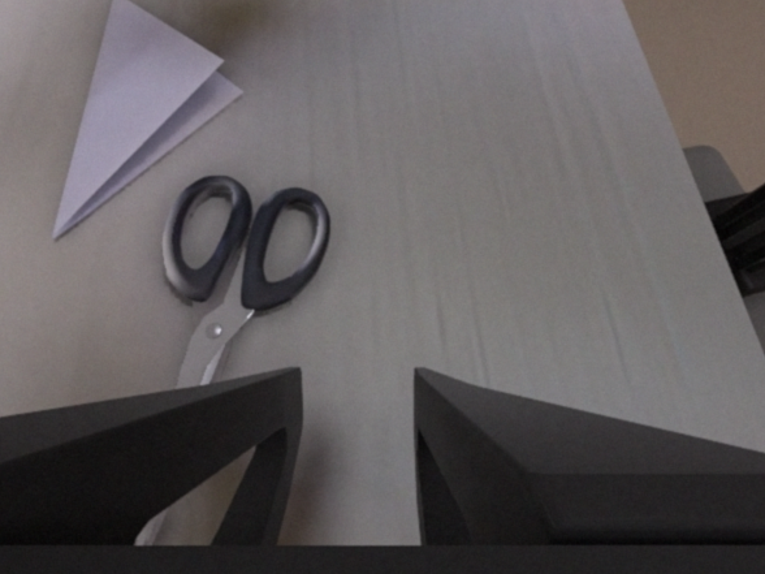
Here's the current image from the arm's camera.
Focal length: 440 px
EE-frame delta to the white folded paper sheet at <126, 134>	left by 104 mm, up by 64 mm and forward by 97 mm
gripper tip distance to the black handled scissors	82 mm
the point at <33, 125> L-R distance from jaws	left by 155 mm
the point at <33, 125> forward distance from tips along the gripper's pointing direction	113 mm
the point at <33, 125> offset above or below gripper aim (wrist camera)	up by 69 mm
